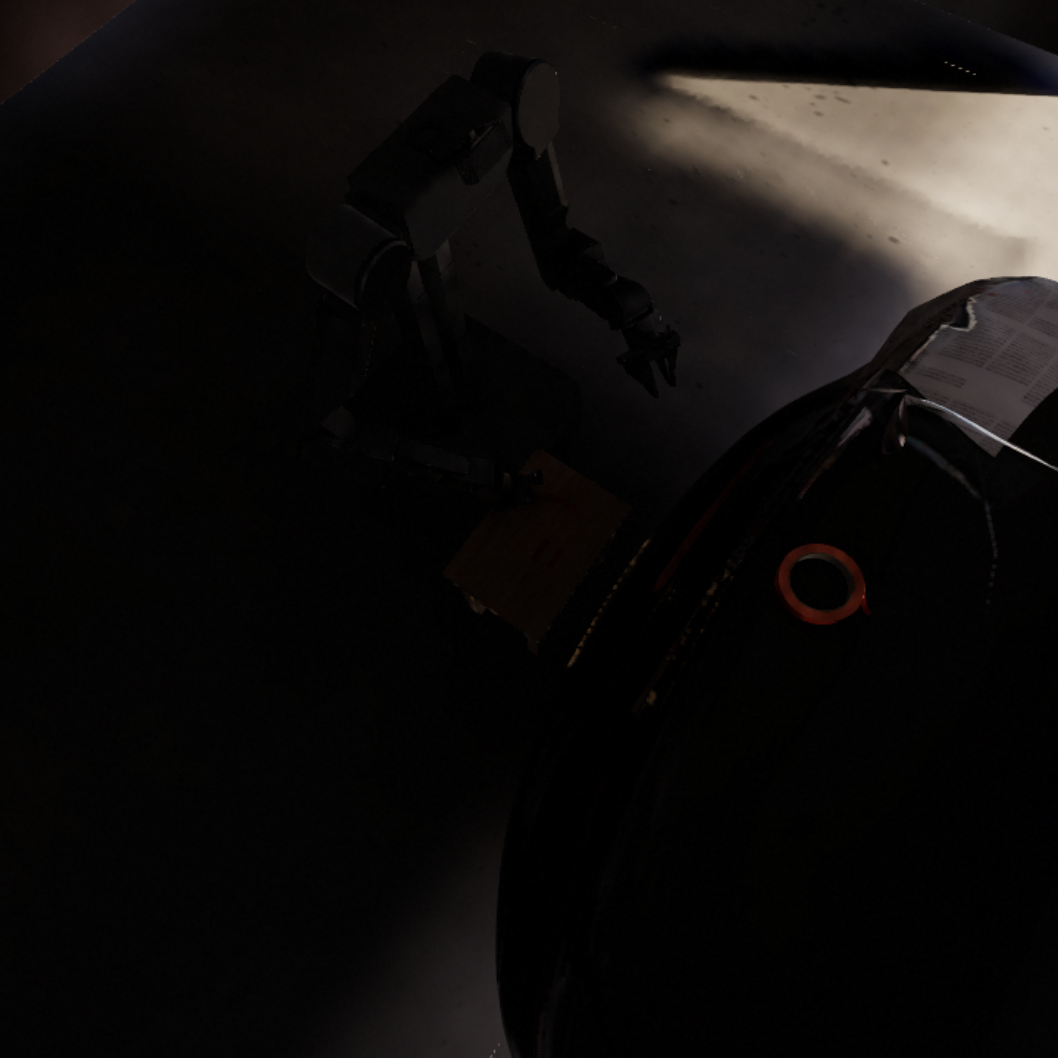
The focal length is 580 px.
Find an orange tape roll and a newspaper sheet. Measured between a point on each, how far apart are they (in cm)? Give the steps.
Orange tape roll: at (823, 550), depth: about 73.0 cm
Newspaper sheet: at (1010, 328), depth: about 83.3 cm
Gap across the image: about 44.9 cm
Depth gap = 83.3 - 73.0 = 10.3 cm
Distance = sqrt(gap across the image^2 + depth gap^2) = sqrt(44.9^2 + 10.3^2) = 46.1 cm
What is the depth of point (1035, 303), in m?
0.854
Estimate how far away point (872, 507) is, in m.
0.760
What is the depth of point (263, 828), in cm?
167.1
